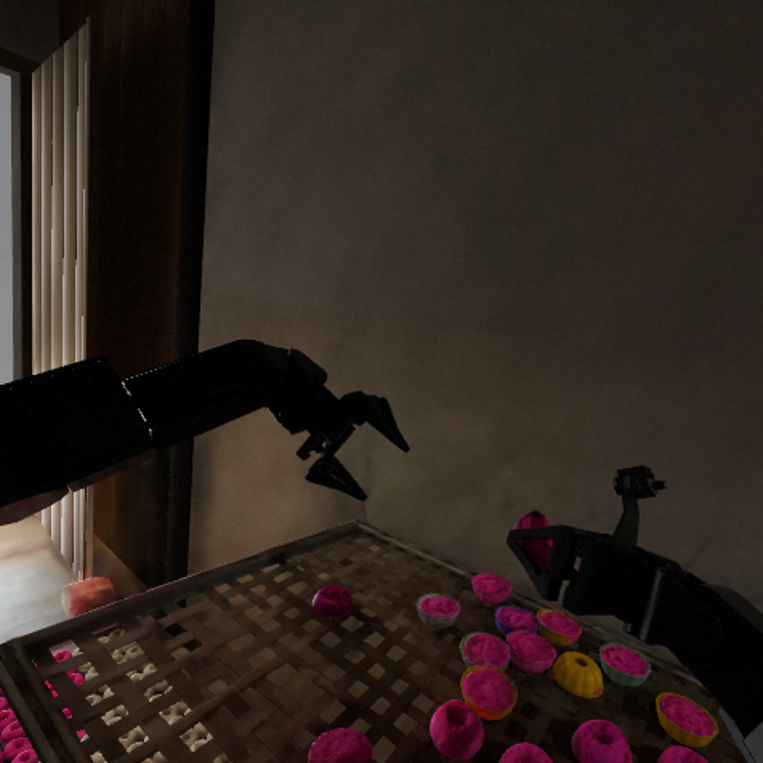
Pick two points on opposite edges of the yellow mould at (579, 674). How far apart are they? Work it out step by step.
Physical span ~ 5.8 cm
Endpoints: (553, 674), (600, 674)
Apparent span = 600 - 553 = 47 px
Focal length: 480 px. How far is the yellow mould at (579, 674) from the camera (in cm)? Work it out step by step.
Distance from the camera = focal length * physical span / apparent span = 480 * 5.8 / 47 = 59.2 cm
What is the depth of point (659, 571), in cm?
37.9
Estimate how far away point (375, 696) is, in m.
0.557
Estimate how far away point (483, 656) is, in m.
0.602
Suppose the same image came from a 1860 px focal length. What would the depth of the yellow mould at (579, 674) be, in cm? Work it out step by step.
Distance from the camera = focal length * physical span / apparent span = 1860 * 5.8 / 47 = 229.5 cm
